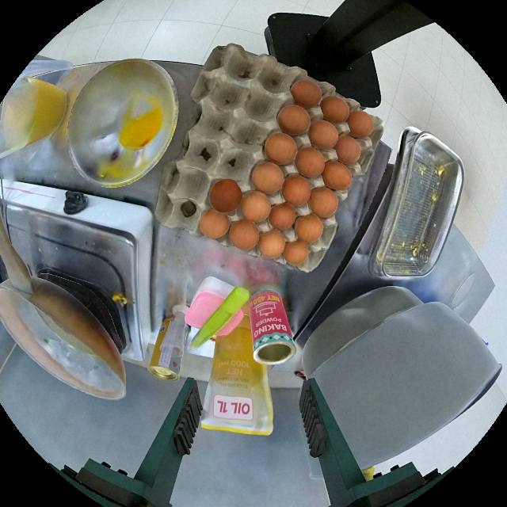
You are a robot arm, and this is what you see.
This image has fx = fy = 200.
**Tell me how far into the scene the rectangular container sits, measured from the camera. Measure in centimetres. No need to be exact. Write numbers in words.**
thirty-five centimetres

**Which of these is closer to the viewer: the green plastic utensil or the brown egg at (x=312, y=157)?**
the brown egg

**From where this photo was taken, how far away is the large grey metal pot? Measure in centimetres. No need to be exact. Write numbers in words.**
twenty-three centimetres

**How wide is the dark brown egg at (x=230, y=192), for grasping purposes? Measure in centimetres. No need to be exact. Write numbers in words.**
five centimetres

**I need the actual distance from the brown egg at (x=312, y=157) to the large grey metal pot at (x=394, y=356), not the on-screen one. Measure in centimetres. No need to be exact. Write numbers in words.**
thirty-two centimetres

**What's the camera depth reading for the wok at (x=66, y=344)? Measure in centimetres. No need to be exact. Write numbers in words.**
twenty-nine centimetres

